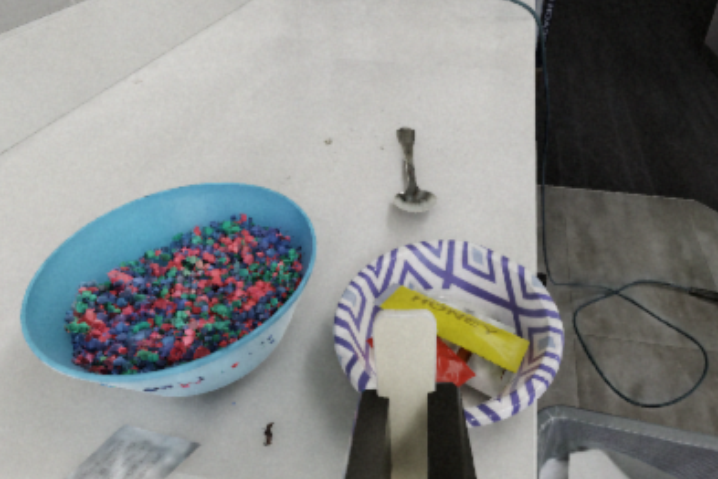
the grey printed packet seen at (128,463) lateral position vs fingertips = 168 millimeters left.
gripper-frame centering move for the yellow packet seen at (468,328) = 30 millimeters right, 129 millimeters down.
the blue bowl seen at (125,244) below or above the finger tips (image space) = Above.
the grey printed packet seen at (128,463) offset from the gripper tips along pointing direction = 106 millimeters.
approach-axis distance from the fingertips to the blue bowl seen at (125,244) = 237 millimeters.
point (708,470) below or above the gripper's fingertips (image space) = Below.
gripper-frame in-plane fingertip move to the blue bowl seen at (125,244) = 223 millimeters left, 100 millimeters down.
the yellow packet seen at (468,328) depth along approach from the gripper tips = 177 millimeters.
